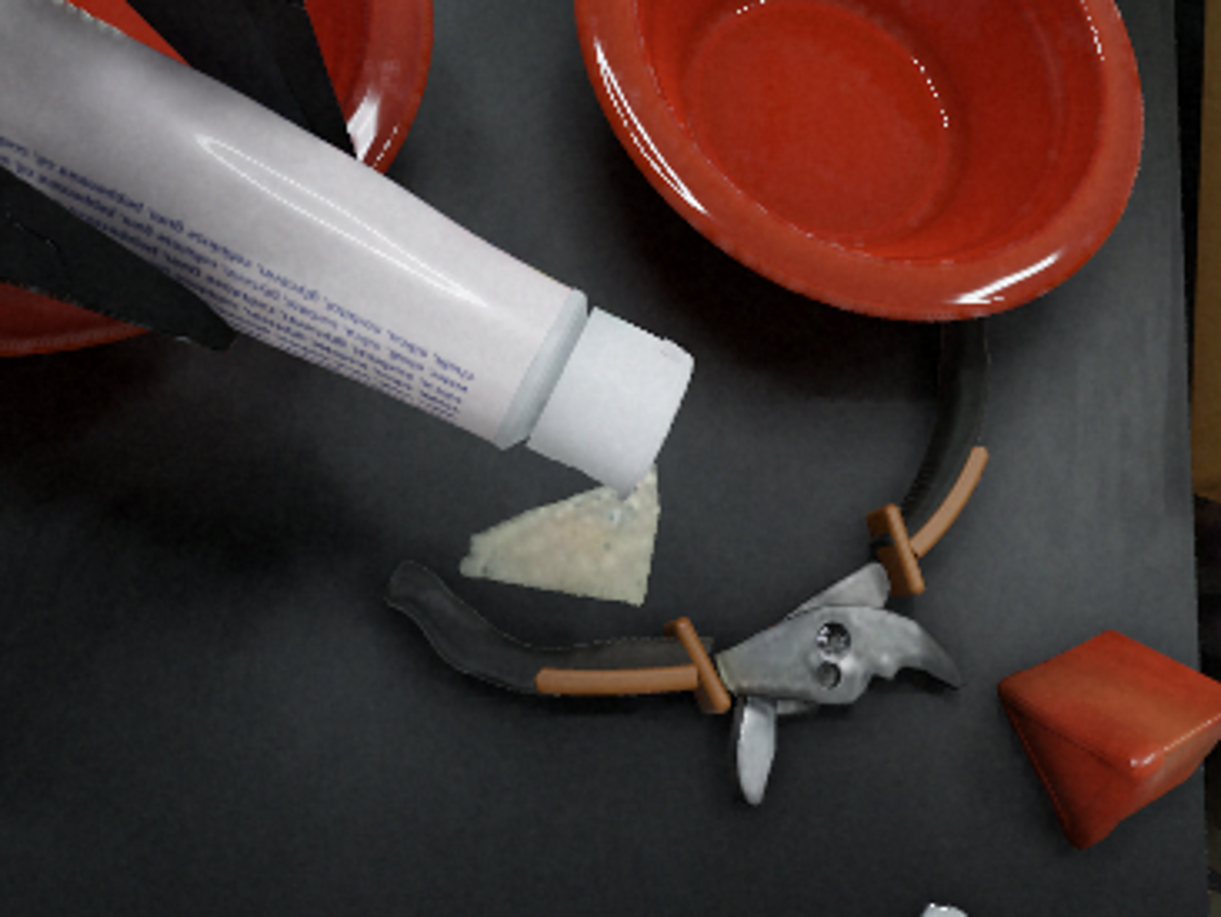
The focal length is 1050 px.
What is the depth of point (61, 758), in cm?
23.1
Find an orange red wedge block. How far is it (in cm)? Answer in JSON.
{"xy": [1099, 705], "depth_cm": 28.2}
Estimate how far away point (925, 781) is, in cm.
28.6
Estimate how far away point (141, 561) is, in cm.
24.8
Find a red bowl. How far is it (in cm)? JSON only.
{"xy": [852, 115], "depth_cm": 35.1}
